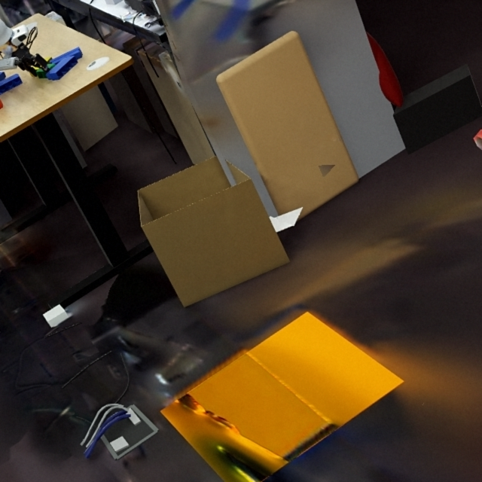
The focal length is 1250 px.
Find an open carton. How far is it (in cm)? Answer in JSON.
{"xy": [190, 236], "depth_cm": 441.2}
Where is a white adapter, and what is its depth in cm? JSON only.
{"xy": [59, 312], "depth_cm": 482.9}
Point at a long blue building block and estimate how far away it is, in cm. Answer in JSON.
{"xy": [61, 71], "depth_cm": 473.2}
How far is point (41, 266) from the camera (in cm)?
530.5
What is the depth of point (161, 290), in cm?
471.6
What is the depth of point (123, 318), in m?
4.652
